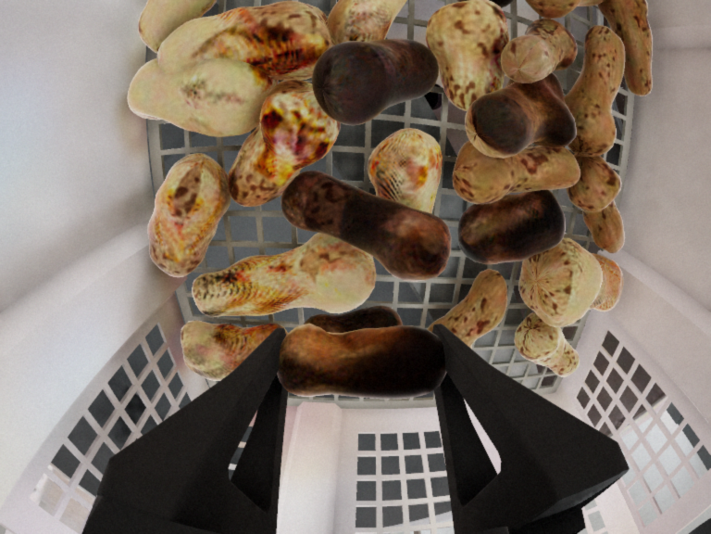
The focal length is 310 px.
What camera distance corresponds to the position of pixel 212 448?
48 mm

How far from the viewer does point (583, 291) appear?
119 millimetres

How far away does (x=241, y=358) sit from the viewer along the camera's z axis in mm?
144

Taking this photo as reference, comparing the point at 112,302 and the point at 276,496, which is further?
the point at 112,302

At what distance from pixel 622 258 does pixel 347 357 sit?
7.14 inches

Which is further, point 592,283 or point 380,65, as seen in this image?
point 592,283

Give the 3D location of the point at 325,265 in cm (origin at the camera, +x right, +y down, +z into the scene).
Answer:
(-1.2, -0.1, 12.7)

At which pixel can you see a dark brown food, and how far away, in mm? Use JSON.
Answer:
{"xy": [362, 358], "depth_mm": 92}

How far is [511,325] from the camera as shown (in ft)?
0.597

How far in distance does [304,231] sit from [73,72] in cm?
48.6

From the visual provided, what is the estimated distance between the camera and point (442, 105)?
127mm

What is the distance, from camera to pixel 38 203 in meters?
0.071

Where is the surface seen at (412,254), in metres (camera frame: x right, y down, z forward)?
(0.019, -0.004, 0.102)

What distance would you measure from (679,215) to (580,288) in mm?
85

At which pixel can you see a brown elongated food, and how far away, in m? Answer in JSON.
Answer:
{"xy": [505, 116], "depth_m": 0.085}

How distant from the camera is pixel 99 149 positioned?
0.322ft

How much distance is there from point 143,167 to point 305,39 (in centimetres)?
10.6

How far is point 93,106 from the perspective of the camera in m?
0.088
